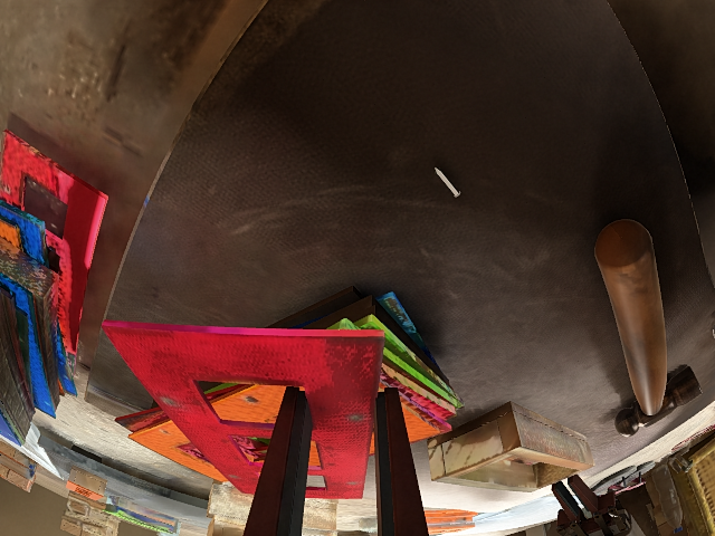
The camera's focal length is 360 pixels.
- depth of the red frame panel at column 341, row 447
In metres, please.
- 0.140m
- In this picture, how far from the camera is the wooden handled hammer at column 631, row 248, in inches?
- 4.6in
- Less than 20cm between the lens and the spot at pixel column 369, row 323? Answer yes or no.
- Yes
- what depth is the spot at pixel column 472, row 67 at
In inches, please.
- 3.9in
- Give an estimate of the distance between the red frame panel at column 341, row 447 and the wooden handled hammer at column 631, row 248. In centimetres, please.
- 14.4cm
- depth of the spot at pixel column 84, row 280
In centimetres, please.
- 18.9cm
